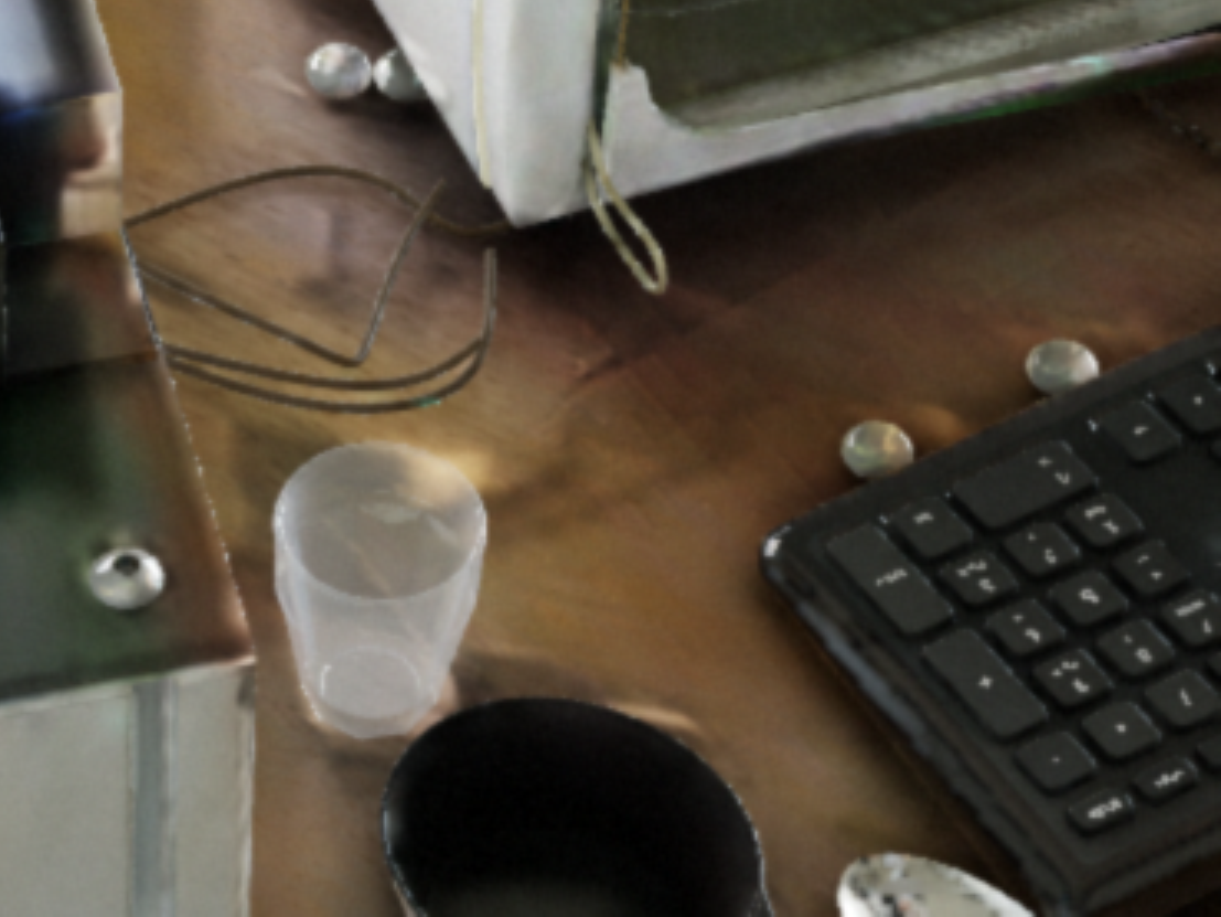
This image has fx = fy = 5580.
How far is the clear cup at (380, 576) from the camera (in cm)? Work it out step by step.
Actual size ≈ 7.3 cm
Edges: (380, 444), (380, 734)
Size in pixels = 734 - 444 = 290 px
Depth = focal length × actual size / size in pixels = 5580 × 7.3 / 290 = 140.5 cm
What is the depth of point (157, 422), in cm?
108.9
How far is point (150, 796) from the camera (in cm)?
109.1
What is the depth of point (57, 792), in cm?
106.2
